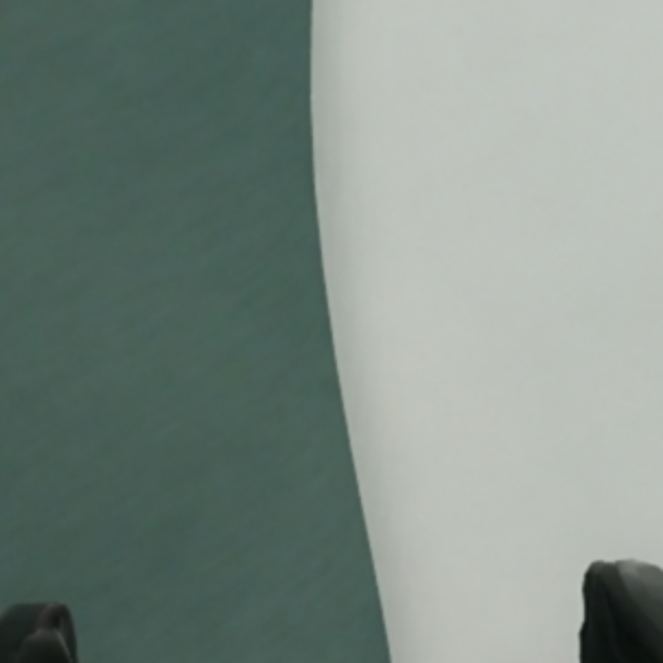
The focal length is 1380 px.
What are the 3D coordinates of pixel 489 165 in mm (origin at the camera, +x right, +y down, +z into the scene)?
(18, -19, 159)

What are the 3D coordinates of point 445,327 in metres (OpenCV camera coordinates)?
(0.013, -0.001, 0.163)

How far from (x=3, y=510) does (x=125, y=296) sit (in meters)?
0.03

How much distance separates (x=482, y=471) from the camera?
166 mm

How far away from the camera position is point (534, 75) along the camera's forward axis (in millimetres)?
158

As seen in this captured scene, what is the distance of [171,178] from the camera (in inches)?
5.98

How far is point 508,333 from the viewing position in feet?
0.54

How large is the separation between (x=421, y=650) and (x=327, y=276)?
48mm

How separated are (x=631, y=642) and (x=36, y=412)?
8.0 cm

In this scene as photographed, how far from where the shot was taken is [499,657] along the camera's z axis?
171 mm

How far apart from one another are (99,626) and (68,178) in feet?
0.17

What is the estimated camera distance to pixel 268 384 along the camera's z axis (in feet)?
0.52

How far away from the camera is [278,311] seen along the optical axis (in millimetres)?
156

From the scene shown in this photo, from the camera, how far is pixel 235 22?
0.15 metres

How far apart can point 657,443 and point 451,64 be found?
5.1 centimetres

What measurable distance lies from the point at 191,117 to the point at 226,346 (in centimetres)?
2.6

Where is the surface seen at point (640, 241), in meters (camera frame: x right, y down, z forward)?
(0.036, -0.010, 0.162)

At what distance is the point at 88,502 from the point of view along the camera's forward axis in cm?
15.7
